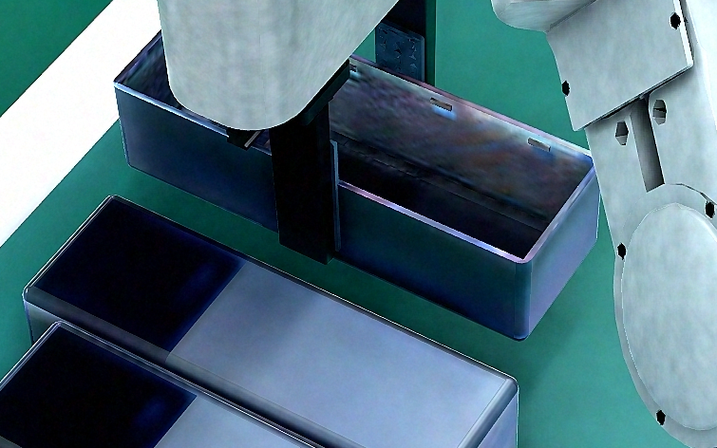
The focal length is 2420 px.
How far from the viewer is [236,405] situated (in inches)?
30.62

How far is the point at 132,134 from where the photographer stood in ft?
2.765

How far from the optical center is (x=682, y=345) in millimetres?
546

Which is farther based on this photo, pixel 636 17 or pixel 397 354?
pixel 397 354

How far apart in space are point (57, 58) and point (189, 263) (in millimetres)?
163

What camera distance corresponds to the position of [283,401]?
772mm

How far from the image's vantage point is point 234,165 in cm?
82.1

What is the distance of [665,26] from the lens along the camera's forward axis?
541 mm

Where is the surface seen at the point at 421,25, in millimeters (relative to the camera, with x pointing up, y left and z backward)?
(67, -21, -809)

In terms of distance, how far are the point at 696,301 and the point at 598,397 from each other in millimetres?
290

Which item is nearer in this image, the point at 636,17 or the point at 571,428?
the point at 636,17

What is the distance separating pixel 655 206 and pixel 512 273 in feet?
0.726

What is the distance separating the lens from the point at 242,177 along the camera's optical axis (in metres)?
0.823

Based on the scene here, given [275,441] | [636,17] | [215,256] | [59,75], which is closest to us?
[636,17]

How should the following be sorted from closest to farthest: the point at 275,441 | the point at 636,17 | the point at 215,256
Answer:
the point at 636,17 < the point at 275,441 < the point at 215,256

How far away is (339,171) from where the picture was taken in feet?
2.802

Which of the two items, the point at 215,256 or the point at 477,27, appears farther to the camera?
the point at 477,27

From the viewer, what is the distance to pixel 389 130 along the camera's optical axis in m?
0.850

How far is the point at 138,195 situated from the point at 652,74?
1.233 feet

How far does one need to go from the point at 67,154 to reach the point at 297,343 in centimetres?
16.2

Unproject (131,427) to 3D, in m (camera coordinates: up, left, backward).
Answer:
(-0.065, 0.072, -0.767)

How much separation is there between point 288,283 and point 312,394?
4.8 centimetres

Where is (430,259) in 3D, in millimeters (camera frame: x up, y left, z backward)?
(-12, -24, -795)
